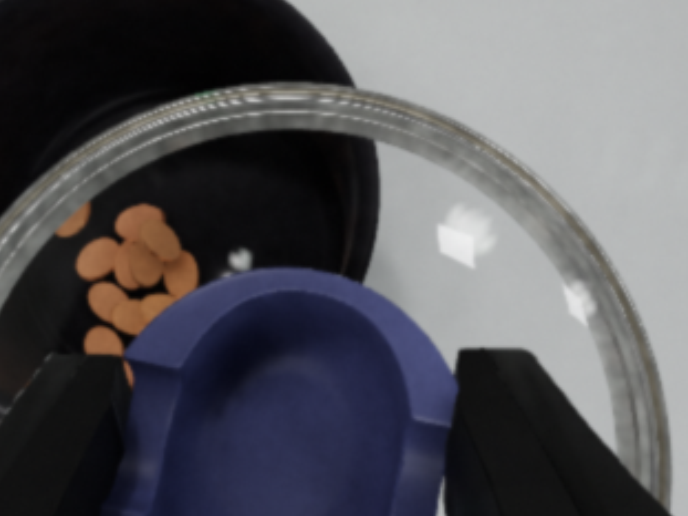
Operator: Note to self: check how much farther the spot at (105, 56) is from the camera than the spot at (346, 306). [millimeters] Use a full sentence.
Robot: Along the depth axis, the spot at (105, 56) lies beyond the spot at (346, 306) by 167 mm.
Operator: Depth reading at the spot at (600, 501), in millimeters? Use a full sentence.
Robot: The spot at (600, 501) sits 73 mm from the camera.
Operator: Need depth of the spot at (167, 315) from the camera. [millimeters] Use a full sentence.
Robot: The distance between the lens and the spot at (167, 315) is 91 mm.
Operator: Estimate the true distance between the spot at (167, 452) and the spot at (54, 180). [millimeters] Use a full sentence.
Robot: Between the spot at (167, 452) and the spot at (54, 180), the distance is 77 mm.
